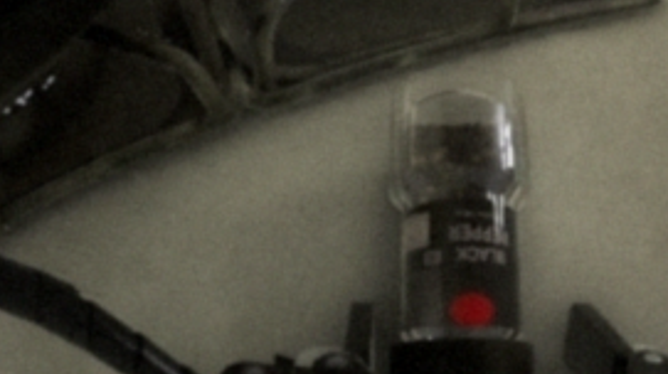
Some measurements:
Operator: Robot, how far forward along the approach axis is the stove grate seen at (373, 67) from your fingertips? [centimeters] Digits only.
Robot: 5.1
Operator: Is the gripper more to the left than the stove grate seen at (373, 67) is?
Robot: nope
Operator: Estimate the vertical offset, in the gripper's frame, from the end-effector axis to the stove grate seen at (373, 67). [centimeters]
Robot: up by 8.4
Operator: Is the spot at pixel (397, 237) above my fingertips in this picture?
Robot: yep
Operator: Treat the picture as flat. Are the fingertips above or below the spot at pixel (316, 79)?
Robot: below
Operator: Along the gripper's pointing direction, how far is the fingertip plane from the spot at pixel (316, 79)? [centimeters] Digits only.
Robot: 4.6
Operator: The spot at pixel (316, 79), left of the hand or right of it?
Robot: left
